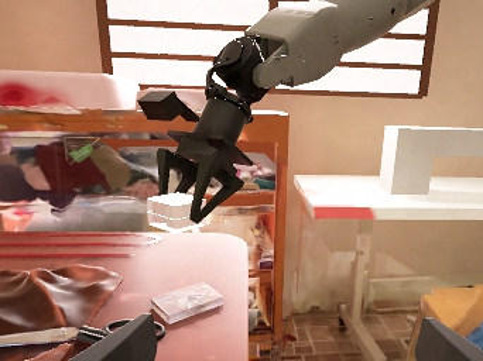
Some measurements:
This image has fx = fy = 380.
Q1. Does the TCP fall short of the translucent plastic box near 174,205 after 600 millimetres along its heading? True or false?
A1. False.

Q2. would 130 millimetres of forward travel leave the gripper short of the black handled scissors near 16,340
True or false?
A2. True.

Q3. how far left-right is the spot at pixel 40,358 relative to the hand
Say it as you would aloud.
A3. Left two hundred thirty-four millimetres.

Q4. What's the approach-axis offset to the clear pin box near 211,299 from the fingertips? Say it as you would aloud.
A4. Two hundred ninety-six millimetres.

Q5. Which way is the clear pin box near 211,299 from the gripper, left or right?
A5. Left.

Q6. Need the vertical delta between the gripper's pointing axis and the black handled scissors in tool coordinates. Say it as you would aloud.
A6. Down two hundred nine millimetres.

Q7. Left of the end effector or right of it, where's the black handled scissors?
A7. Left.

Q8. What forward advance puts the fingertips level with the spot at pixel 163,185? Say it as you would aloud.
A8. Three hundred fifty-four millimetres.

